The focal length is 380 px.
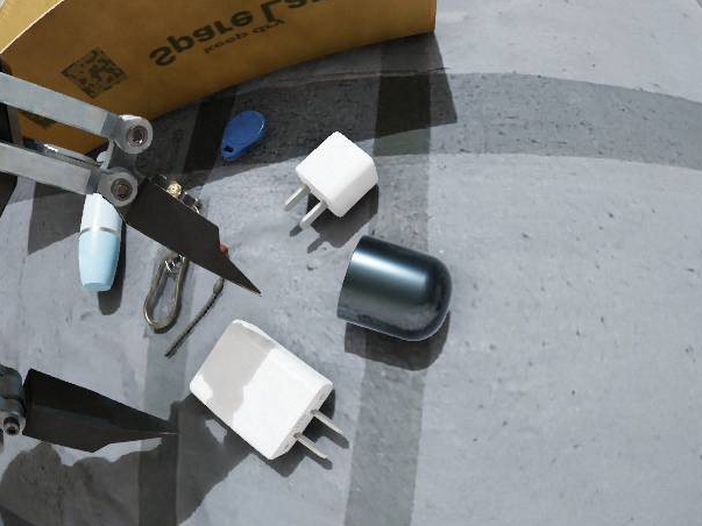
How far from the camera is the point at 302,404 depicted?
13.7 cm

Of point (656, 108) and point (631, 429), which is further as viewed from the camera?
point (656, 108)

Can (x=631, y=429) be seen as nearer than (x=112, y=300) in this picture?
Yes

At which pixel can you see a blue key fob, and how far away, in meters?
[242, 132], 0.201 meters

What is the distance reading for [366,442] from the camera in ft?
0.503

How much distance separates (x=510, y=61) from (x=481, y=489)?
229mm

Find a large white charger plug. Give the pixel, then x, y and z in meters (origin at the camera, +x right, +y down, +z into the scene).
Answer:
(249, 377), at (-0.041, 0.046, 0.144)

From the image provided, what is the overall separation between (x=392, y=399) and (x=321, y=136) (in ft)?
0.454

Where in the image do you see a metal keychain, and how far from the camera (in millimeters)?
(165,257), 190 millimeters

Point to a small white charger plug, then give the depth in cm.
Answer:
(337, 185), 16.1 cm

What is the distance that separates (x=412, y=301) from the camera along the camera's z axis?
0.138 m

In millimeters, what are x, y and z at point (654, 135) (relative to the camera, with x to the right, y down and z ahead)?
(181, -75, 166)

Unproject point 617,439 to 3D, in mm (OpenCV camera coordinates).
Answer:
(123, 82, 132)

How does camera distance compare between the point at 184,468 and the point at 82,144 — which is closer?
the point at 184,468

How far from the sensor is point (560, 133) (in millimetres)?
176

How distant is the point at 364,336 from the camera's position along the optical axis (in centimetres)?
16.7

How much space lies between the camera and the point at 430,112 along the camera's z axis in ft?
0.626

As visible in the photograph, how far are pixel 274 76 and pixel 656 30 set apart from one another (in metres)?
0.289

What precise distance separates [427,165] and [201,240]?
0.400 ft

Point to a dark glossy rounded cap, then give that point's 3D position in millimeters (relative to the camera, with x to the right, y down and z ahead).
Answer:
[387,286], at (13, 9, 140)

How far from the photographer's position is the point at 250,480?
0.153 m

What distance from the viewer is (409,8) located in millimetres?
183
